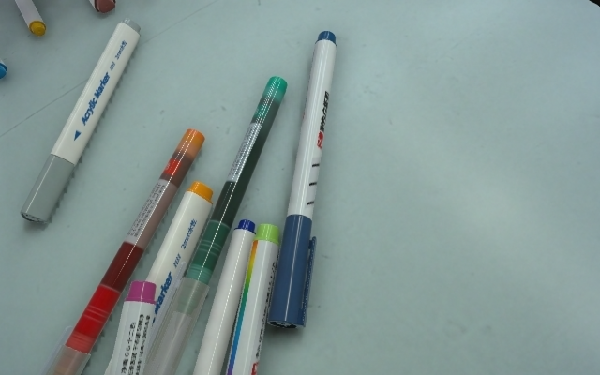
Query: Please report the distance between the lens and the grey pen cap at x=48, y=179.
Result: 209mm
Query: Given point x=104, y=155 and the white pen at x=249, y=314, return the one closer to the camera.
Result: The white pen at x=249, y=314
Query: What distance separates the grey pen cap at x=48, y=179 from the white pen at x=249, y=314?
Result: 120mm
Query: Judging from the image, how far is point x=105, y=302 from point x=214, y=333?
Result: 48mm
Query: Give me the depth of point x=504, y=344.
Result: 150mm
Query: please estimate depth for point x=214, y=333
Result: 160mm
